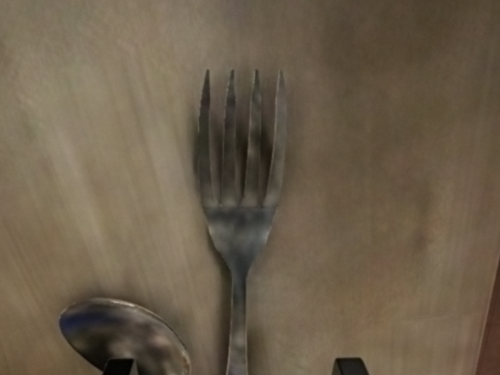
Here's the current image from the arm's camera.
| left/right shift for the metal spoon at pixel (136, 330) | 4cm left. |
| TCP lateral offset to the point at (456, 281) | 9cm right. |
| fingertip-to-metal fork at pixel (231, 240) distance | 4cm. |
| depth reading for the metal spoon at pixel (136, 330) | 15cm. |
